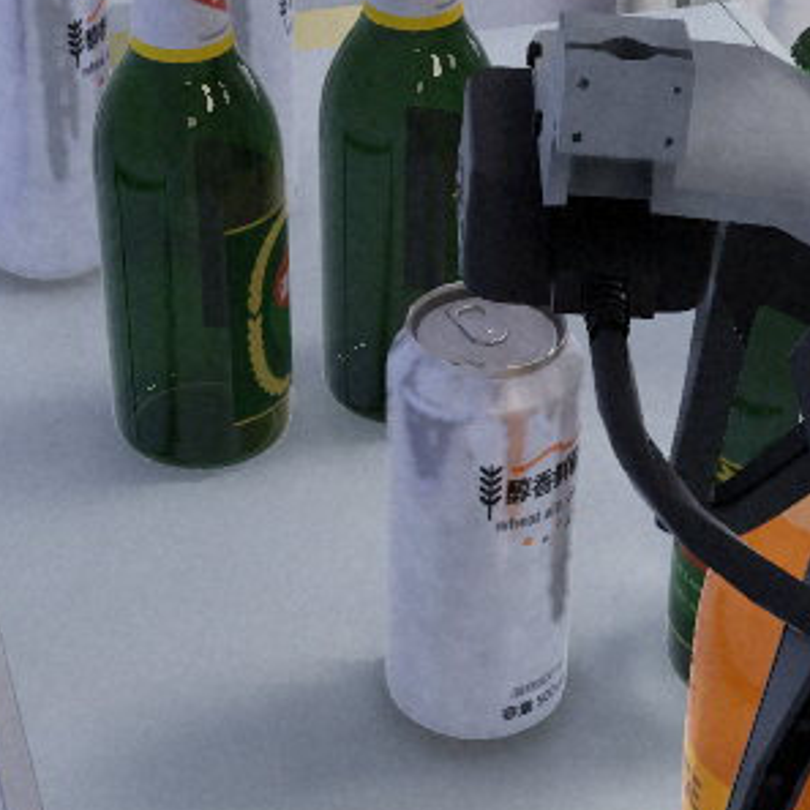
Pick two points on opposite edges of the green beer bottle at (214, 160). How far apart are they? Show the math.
Physical size ≈ 7.3 cm
Endpoints: (93, 166), (283, 157)
Apparent size = √((283 - 93)² + (166 - 157)²) = 190 px
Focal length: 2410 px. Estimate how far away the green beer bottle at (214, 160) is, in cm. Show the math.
Depth = focal length · physical size / apparent size = 2410 · 7.3 / 190 = 92.6 cm
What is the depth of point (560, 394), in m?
0.791
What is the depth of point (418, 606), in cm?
84.0
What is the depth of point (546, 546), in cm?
82.6
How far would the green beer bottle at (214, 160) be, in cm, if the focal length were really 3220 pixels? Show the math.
Depth = focal length · physical size / apparent size = 3220 · 7.3 / 190 = 123.7 cm
